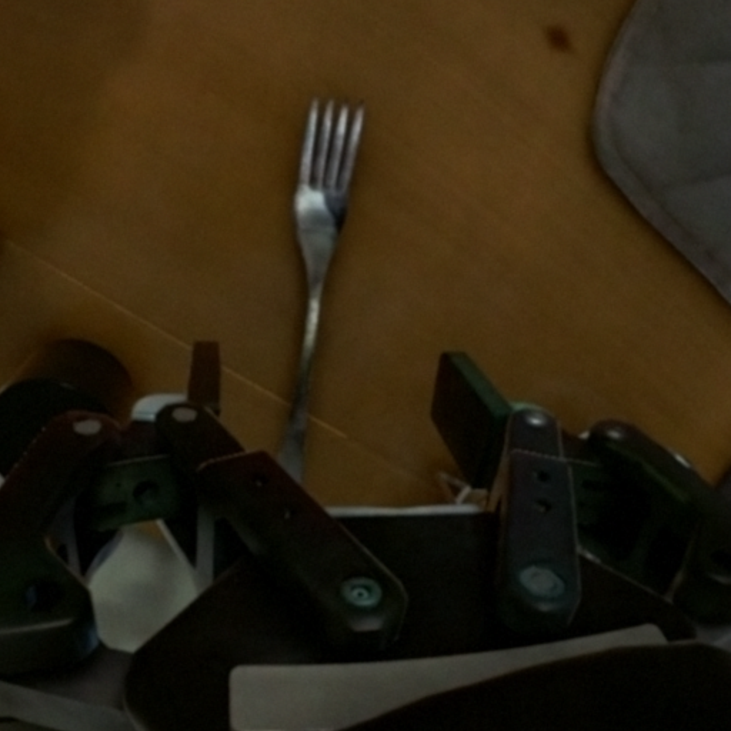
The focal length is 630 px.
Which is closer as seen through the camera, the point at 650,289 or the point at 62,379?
the point at 62,379

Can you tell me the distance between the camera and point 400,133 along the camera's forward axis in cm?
23.4

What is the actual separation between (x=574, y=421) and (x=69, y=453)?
26.2 centimetres

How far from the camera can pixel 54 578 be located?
0.236 ft

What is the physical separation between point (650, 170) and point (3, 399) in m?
0.28

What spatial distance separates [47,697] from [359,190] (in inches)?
8.28

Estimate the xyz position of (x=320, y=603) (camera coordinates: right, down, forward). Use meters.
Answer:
(-0.005, 0.029, 0.074)

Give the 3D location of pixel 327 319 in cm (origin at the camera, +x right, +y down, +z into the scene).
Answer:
(-1.6, -1.9, 25.9)

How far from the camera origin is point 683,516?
0.11m

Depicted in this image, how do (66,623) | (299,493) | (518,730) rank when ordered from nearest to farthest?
1. (518,730)
2. (66,623)
3. (299,493)

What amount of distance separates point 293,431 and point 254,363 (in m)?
0.04

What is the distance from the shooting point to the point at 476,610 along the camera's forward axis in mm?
84

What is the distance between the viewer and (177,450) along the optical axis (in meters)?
0.11

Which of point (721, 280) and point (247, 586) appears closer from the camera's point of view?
point (247, 586)

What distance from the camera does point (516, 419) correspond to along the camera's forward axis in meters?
0.13

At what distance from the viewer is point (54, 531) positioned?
85 mm

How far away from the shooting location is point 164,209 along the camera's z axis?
22.7 centimetres
